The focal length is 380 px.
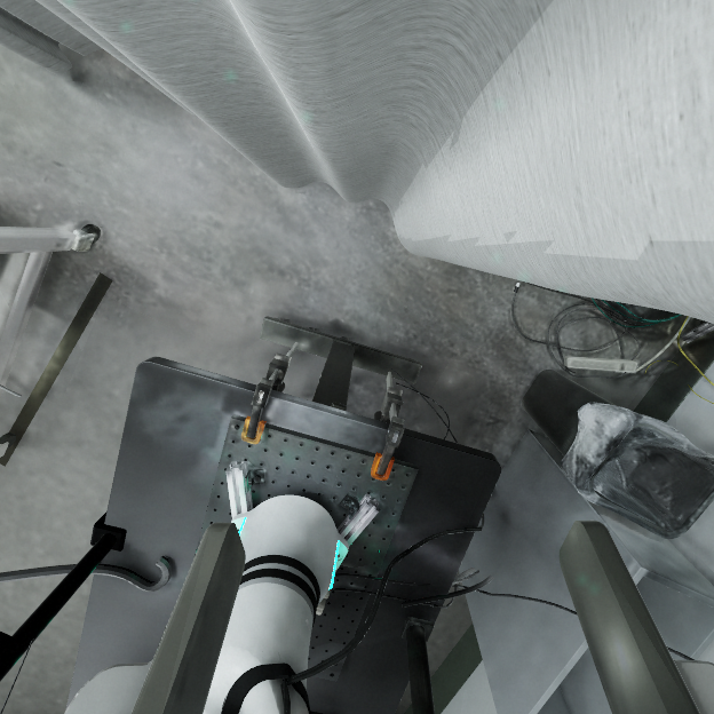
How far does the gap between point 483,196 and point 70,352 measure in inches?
65.07

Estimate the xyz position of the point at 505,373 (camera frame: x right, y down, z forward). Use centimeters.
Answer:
(58.5, 5.5, 145.8)

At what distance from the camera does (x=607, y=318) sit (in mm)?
1377

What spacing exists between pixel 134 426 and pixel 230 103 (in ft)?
1.730

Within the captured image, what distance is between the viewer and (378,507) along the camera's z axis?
62.7 centimetres

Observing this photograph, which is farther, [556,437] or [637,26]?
[556,437]

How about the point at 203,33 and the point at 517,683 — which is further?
the point at 517,683

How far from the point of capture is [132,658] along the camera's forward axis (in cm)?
77.1

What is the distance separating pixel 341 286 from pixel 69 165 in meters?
0.989

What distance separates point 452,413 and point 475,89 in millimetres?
1343

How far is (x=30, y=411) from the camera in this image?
1.570m

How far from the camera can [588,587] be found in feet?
0.296

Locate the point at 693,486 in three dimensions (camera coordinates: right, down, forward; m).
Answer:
(0.945, 0.356, 1.032)

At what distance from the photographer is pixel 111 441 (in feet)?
5.249

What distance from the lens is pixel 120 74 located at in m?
1.201

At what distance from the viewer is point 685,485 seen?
1047mm

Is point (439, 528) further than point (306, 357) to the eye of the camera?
No
